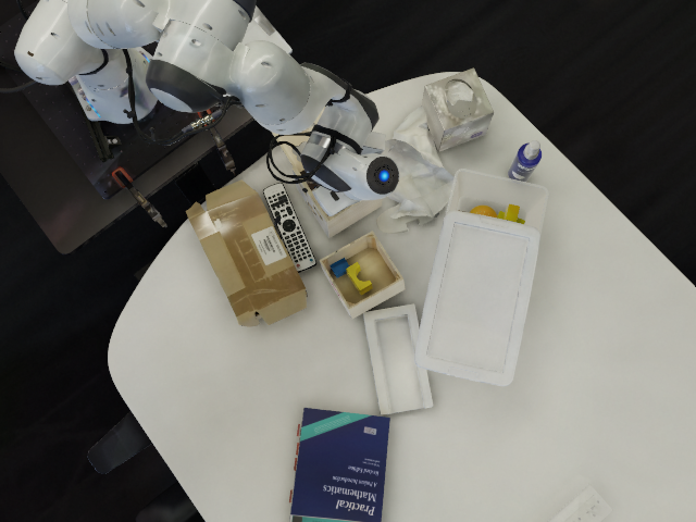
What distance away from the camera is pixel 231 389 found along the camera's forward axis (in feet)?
6.259

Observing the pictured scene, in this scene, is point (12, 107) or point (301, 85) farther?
point (12, 107)

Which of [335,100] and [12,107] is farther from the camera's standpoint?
[12,107]

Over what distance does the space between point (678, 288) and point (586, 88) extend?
1081 millimetres

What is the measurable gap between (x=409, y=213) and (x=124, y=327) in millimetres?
668

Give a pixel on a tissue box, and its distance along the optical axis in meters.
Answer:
(461, 109), 1.956 meters

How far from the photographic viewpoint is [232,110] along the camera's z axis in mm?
1880

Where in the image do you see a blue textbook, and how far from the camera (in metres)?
(330, 452), 1.830 metres

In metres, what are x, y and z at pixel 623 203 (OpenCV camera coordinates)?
(0.849, -0.176, 2.751)

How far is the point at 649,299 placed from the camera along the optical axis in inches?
76.12

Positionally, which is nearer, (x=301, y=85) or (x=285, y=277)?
(x=301, y=85)

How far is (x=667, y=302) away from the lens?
193.1cm

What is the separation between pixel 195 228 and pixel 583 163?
54.73 inches

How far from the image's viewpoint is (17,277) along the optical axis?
8.969ft

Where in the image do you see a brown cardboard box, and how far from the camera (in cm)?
[269, 273], 189.7 cm

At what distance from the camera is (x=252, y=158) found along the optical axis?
9.190 ft

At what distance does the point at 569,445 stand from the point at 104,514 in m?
1.410

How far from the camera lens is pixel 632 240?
1.961 metres

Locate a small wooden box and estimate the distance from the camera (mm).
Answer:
[353, 303], 1855 mm

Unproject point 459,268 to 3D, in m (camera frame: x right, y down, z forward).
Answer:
(0.229, 0.014, 1.834)

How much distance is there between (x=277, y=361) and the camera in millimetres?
1919
